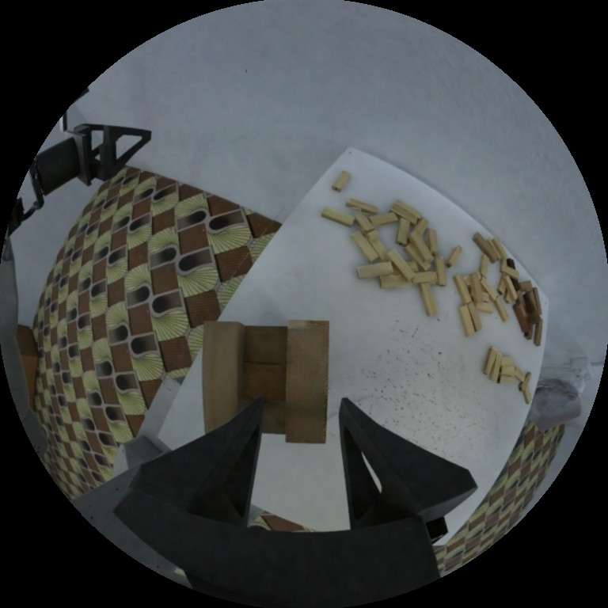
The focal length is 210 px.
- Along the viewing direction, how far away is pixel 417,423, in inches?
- 9.8 in
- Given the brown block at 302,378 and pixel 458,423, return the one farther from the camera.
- Pixel 458,423
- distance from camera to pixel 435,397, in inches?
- 10.1 in
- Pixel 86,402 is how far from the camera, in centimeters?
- 68.1 cm
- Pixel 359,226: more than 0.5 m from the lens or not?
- No
